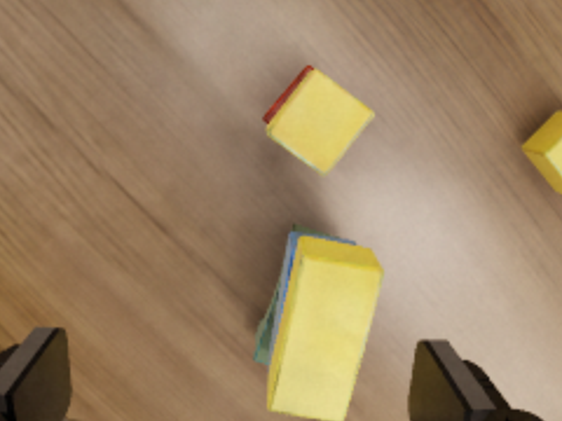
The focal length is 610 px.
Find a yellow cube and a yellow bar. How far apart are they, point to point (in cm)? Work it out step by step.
Yellow cube: at (296, 127), depth ≈ 22.2 cm
Yellow bar: at (329, 316), depth ≈ 20.8 cm
Offset across the image ≈ 6.9 cm
Depth offset = 22.2 − 20.8 = 1.4 cm
Total distance = √(offset across the image² + depth offset²) = √(6.9² + 1.4²) = 7.0 cm
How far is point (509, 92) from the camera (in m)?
0.272
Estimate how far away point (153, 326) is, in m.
0.305
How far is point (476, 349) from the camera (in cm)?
30.6
